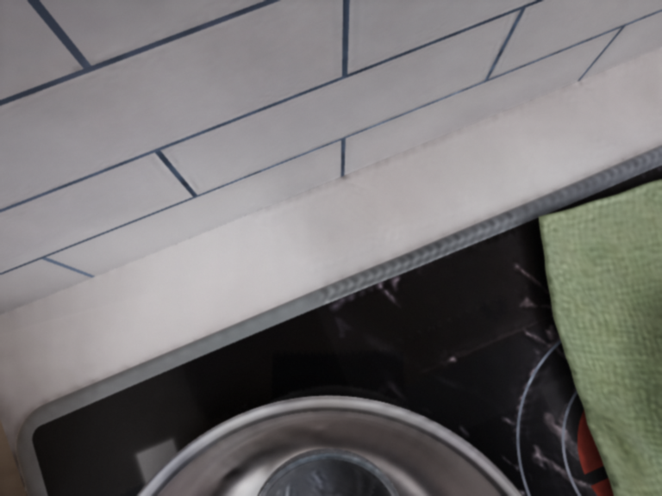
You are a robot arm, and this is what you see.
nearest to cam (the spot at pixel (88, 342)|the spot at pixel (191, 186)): spot at pixel (191, 186)
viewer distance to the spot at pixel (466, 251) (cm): 20.0
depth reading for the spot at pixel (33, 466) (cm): 18.7
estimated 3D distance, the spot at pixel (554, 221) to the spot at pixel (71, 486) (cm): 18.6
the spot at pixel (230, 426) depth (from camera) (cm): 14.2
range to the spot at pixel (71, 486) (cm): 18.5
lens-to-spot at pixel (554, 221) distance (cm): 19.5
